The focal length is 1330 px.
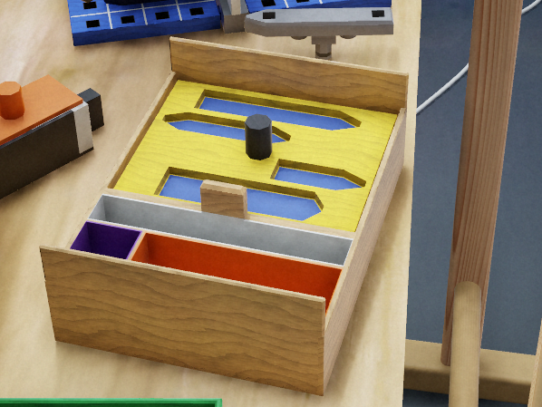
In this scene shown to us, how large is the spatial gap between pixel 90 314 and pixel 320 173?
144 millimetres

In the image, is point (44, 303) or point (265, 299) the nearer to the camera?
point (265, 299)

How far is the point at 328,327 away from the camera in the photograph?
0.596m

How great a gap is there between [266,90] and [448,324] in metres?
0.745

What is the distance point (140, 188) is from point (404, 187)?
149 millimetres

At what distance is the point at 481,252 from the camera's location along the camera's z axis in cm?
135.1

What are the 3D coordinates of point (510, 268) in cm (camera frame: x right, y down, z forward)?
(29.6, 8.1, 164.5)

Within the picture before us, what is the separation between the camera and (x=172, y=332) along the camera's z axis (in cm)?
61.6

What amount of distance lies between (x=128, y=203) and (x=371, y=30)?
21.8 centimetres

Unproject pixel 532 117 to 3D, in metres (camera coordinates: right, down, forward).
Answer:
(0.369, -0.122, 1.880)

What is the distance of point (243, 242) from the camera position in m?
0.658

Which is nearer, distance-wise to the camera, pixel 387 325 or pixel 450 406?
pixel 387 325

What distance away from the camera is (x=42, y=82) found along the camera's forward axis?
748 millimetres

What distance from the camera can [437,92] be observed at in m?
1.916

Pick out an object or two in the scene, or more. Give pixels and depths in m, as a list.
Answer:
- long gray toy ship [304, 21]: 0.801 m
- box [61, 123]: 0.730 m

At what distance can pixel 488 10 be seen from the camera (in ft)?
3.833

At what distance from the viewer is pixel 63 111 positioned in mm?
730
